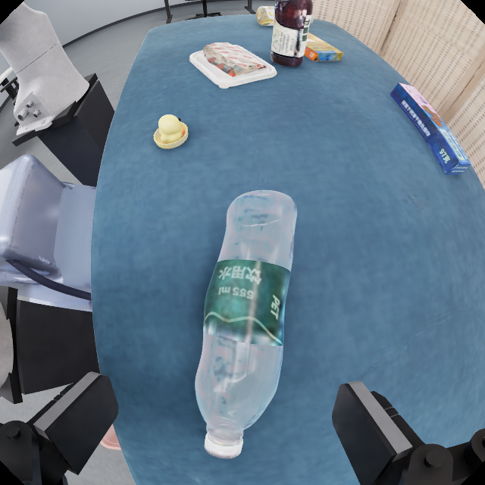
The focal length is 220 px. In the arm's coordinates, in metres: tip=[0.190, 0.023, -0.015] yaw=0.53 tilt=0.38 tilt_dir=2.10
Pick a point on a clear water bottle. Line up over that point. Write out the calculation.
Clear water bottle: pixel (262, 262)
Going straight down, the gripper lands at: (230, 365)
Offset right in the picture ≈ 0.021 m
Offset up in the picture ≈ 0.070 m
Picture right, in the arm's axes = (cos(yaw), sin(yaw)) = (cos(0.53), sin(0.53)) = (0.863, 0.506)
Picture up, in the arm's axes = (-sin(yaw), cos(yaw)) = (-0.506, 0.863)
Move = offset right * picture right + offset up * picture up = 0.021 * (0.863, 0.506) + 0.070 * (-0.506, 0.863) = (-0.017, 0.071) m
Goal = tip + move = (0.190, 0.023) + (-0.017, 0.071) = (0.173, 0.094) m
Length of the move = sqrt((-0.017)^2 + 0.071^2) = 0.073 m
Lined up already (within 0.02 m)? 0.073 >= 0.02, so no
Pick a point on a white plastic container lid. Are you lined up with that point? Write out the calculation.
White plastic container lid: pixel (217, 77)
Going straight down, the gripper lands at: (230, 365)
Offset right in the picture ≈ -0.038 m
Offset up in the picture ≈ 0.405 m
Picture right, in the arm's axes = (cos(yaw), sin(yaw)) = (cos(0.53), sin(0.53)) = (0.863, 0.506)
Picture up, in the arm's axes = (-sin(yaw), cos(yaw)) = (-0.506, 0.863)
Move = offset right * picture right + offset up * picture up = -0.038 * (0.863, 0.506) + 0.405 * (-0.506, 0.863) = (-0.238, 0.330) m
Goal = tip + move = (0.190, 0.023) + (-0.238, 0.330) = (-0.048, 0.353) m
Length of the move = sqrt((-0.238)^2 + 0.330^2) = 0.407 m
Lined up (within 0.02 m)? 0.407 >= 0.02, so no
